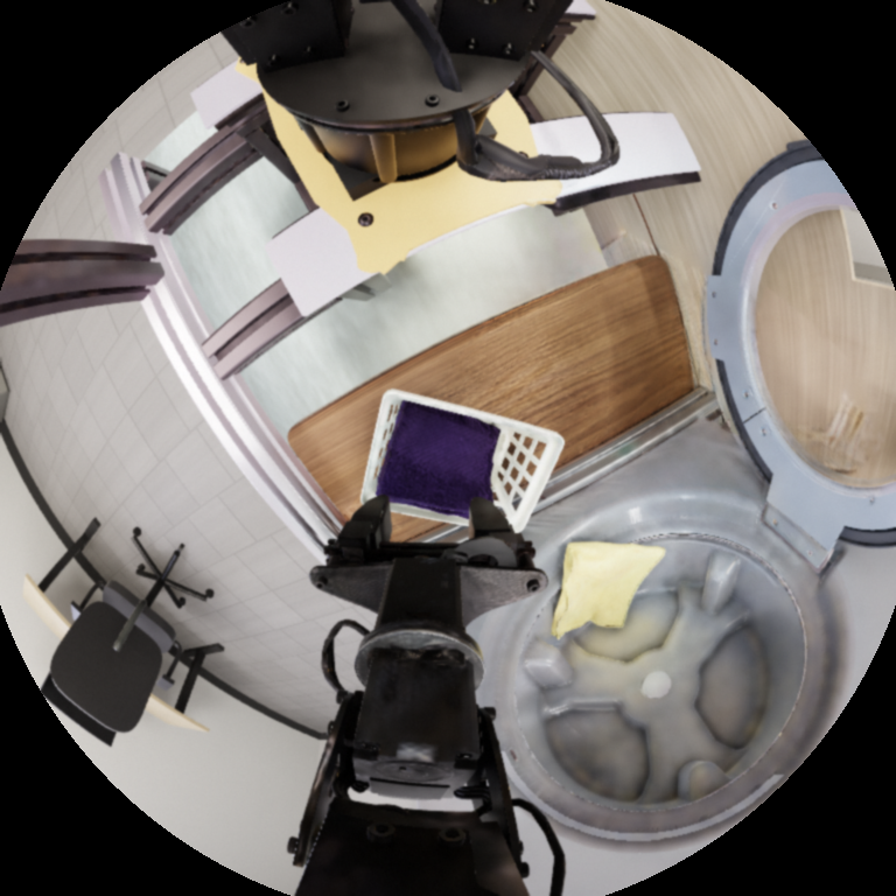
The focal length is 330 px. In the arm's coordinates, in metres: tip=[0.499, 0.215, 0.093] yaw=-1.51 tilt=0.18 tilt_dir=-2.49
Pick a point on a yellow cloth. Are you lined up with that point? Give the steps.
Yellow cloth: at (613, 588)
Spot straight below the gripper: (423, 437)
Error right in the picture ≈ 0.175 m
Error up in the picture ≈ -0.127 m
Picture right, in the arm's axes = (cos(yaw), sin(yaw)) = (cos(-1.51), sin(-1.51)) = (0.061, -0.998)
Picture up, in the arm's axes = (-sin(yaw), cos(yaw)) = (0.998, 0.061)
Move = error right × picture right + error up × picture up = 0.175 × (0.061, -0.998) + (-0.127) × (0.998, 0.061) = (-0.116, -0.182) m
New position = tip + move = (0.499, 0.215) + (-0.116, -0.182) = (0.383, 0.033) m
Distance to move = √((-0.116)² + (-0.182)²) = 0.216 m
Lined up (within 0.02 m)? 0.216 ≥ 0.02, so no
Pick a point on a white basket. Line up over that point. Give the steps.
White basket: at (526, 496)
Spot straight below the gripper: (423, 437)
Error right in the picture ≈ 0.088 m
Error up in the picture ≈ -0.043 m
Picture right, in the arm's axes = (cos(yaw), sin(yaw)) = (cos(-1.51), sin(-1.51)) = (0.061, -0.998)
Picture up, in the arm's axes = (-sin(yaw), cos(yaw)) = (0.998, 0.061)
Move = error right × picture right + error up × picture up = 0.088 × (0.061, -0.998) + (-0.043) × (0.998, 0.061) = (-0.038, -0.090) m
New position = tip + move = (0.499, 0.215) + (-0.038, -0.090) = (0.461, 0.125) m
Distance to move = √((-0.038)² + (-0.090)²) = 0.098 m
Lined up before moving (within 0.02 m)? 0.098 ≥ 0.02, so no
